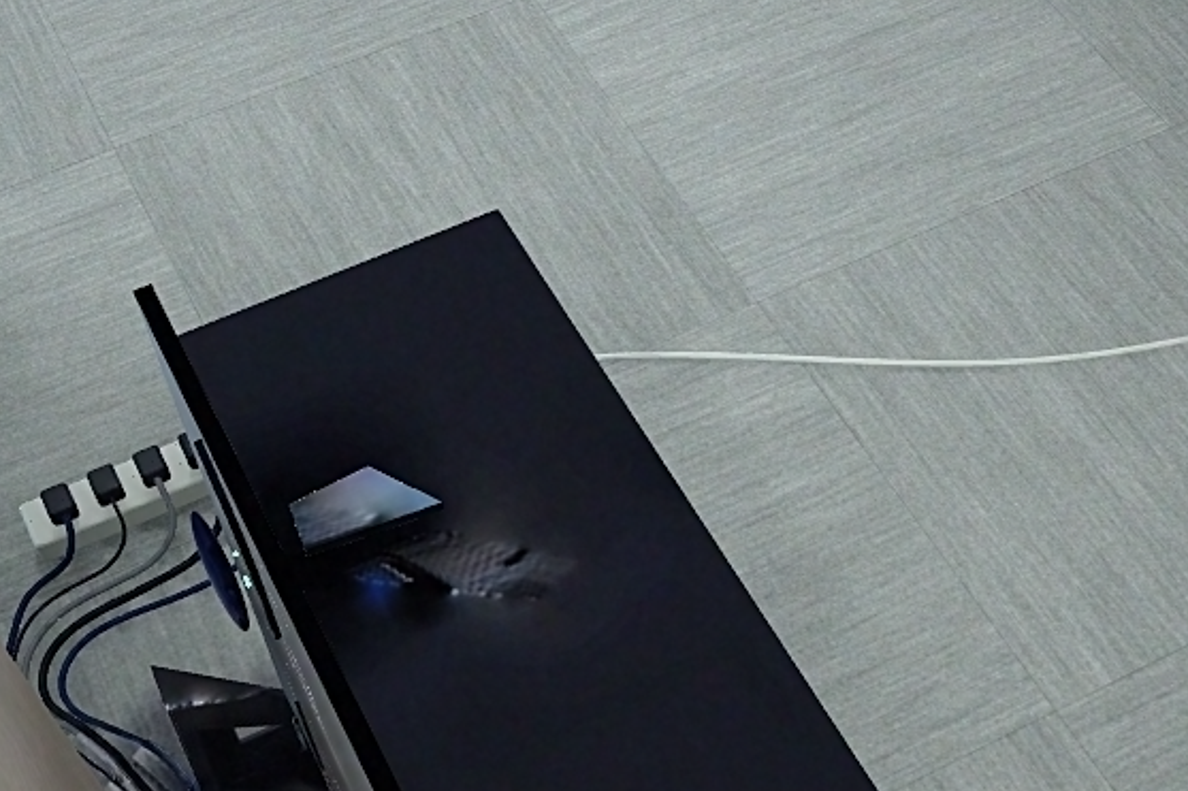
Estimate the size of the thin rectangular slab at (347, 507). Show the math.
Physical size ≈ 6.2 cm
Endpoints: (296, 526), (411, 486)
Size in pixels = √((411 − 296)² + (526 − 486)²) = 122 px
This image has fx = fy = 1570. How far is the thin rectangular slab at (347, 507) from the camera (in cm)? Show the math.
Depth = focal length × physical size / size in pixels = 1570 × 6.2 / 122 = 79.8 cm
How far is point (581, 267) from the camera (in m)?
1.579
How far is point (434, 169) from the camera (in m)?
1.648
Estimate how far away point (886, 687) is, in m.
1.349
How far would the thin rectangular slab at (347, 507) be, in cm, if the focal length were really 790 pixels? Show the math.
Depth = focal length × physical size / size in pixels = 790 × 6.2 / 122 = 40.1 cm
